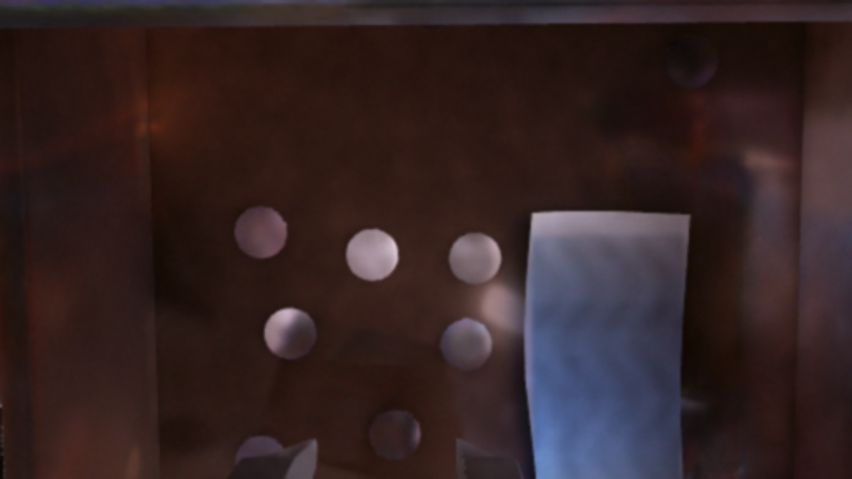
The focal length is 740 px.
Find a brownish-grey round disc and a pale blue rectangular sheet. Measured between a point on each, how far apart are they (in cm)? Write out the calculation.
Brownish-grey round disc: pixel (400, 441), depth: about 35.6 cm
Pale blue rectangular sheet: pixel (591, 341), depth: about 34.3 cm
Difference across the image: about 10.2 cm
Depth difference = 35.6 - 34.3 = 1.3 cm
Distance = sqrt(difference across the image^2 + depth difference^2) = sqrt(10.2^2 + 1.3^2) = 10.3 cm
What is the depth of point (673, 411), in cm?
34.5
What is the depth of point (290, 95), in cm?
34.8
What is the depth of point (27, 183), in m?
0.244
